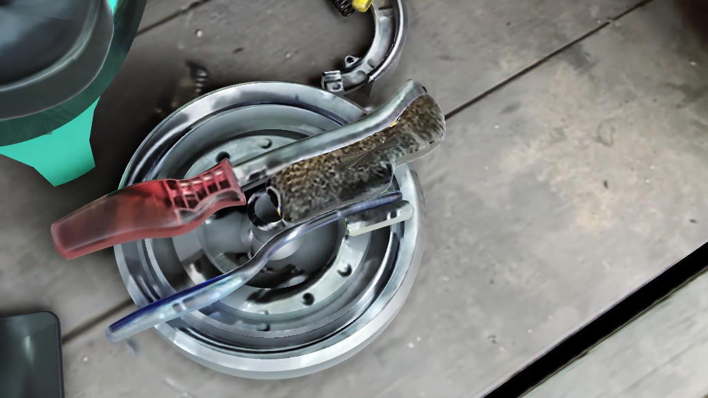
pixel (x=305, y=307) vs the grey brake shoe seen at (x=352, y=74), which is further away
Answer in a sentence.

The farther one is the grey brake shoe seen at (x=352, y=74).

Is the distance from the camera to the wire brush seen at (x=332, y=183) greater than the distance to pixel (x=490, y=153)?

Nope.

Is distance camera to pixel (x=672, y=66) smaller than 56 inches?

Yep.

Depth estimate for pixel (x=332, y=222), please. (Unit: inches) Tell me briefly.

20.7 inches or so.

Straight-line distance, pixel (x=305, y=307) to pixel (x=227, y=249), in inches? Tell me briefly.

2.6 inches

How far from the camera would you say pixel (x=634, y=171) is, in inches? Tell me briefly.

Approximately 22.4 inches.

